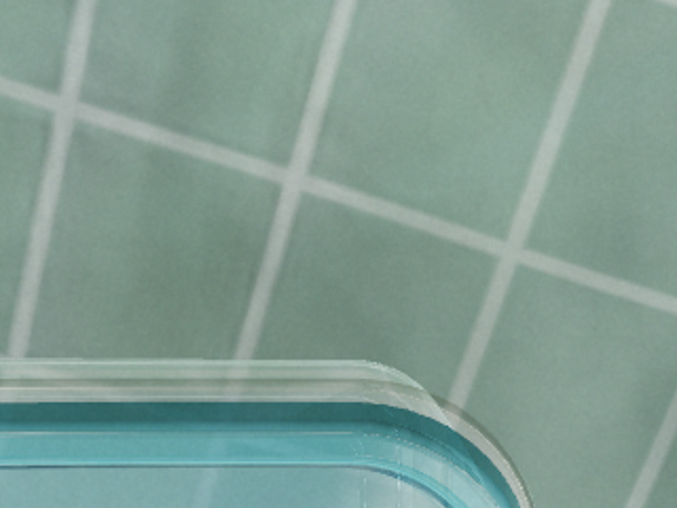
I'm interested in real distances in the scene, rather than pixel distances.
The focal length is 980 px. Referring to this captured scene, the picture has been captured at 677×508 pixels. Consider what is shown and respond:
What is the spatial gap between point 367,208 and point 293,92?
0.023 meters

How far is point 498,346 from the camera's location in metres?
0.174

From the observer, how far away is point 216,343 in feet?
0.588

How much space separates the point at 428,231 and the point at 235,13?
0.047 m

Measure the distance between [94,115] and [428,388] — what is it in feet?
0.243

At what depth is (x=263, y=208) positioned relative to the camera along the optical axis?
0.570ft

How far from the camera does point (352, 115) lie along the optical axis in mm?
168

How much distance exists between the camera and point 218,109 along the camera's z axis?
17.1cm

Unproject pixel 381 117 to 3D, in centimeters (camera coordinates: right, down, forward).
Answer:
(0.8, -2.3, 16.8)

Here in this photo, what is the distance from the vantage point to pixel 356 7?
0.539 ft

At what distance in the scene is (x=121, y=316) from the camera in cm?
18.0

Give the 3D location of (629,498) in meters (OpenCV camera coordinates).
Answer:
(0.055, 0.046, 0.178)

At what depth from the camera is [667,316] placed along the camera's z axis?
17.0 cm

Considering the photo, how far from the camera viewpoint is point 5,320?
0.183 meters

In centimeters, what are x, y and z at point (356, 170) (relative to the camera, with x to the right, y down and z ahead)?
(0.3, -1.4, 17.0)
